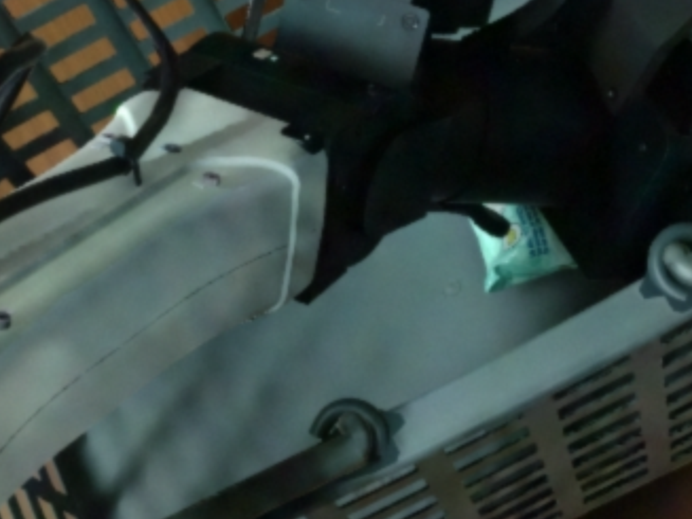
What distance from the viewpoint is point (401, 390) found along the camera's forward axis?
2.506 feet

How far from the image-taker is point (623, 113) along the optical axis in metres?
0.66

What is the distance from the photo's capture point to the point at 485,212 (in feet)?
2.29

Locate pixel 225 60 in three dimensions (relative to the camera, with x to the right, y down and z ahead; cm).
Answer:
(-3.7, -6.1, 57.2)

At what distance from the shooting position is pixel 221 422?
0.78 metres

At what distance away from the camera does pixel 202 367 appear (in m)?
0.79

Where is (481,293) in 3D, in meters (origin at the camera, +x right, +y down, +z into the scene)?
(0.056, 0.014, 0.773)

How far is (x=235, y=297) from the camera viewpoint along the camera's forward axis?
1.714ft

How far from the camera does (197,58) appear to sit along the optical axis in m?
0.57

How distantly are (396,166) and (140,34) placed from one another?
35.8 cm

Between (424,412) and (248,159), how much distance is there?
86 millimetres

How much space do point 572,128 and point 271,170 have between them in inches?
6.77

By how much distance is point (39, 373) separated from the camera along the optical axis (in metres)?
0.44

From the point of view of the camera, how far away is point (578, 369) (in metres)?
0.49

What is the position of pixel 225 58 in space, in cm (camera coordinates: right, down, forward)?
(-3.7, -6.2, 57.3)
